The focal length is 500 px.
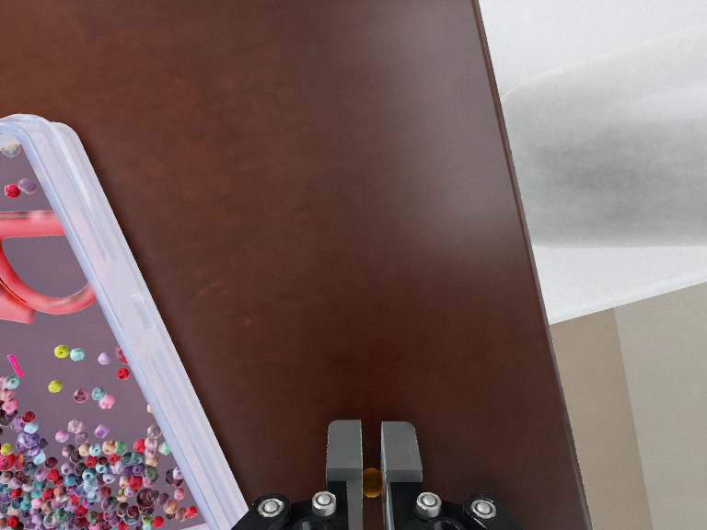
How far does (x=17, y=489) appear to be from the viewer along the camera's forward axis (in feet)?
0.447

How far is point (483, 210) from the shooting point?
0.387ft

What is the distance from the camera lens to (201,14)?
107 mm

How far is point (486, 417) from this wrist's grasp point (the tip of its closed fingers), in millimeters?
33

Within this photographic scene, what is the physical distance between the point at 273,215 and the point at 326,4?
0.047 metres

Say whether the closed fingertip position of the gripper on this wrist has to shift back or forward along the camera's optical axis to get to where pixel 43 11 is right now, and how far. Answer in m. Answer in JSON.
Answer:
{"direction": "back", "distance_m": 0.019}

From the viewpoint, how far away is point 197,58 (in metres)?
0.109

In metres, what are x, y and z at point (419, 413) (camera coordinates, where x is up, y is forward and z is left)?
(-0.040, 0.133, -0.018)

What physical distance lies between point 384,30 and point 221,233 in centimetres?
5.9

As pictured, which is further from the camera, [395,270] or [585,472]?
[585,472]

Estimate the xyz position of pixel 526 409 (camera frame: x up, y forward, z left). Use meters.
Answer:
(-0.038, 0.132, -0.046)

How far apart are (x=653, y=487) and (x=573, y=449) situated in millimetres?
1153

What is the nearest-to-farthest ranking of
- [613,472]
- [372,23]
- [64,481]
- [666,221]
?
[372,23]
[64,481]
[666,221]
[613,472]

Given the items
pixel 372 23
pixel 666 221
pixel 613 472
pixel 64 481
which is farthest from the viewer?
pixel 613 472

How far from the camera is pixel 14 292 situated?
0.385ft

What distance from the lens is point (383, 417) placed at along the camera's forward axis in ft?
0.438

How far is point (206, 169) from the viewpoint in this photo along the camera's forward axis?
116 millimetres

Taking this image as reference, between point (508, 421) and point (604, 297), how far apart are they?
58.5 cm

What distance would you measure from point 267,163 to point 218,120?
0.014m

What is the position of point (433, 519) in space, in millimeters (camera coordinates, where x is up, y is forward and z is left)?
(-47, 92, -15)

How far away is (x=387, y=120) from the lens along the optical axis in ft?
0.369

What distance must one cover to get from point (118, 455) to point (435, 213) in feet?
0.339

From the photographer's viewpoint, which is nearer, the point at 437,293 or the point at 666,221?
the point at 437,293

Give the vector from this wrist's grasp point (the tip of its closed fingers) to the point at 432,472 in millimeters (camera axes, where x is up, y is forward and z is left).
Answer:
(-10, 12, -17)

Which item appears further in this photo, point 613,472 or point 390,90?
point 613,472

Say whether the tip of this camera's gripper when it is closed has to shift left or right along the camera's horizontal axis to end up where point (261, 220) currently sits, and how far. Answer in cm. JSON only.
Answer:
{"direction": "left", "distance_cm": 2.6}

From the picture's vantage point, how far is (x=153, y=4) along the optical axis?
107mm
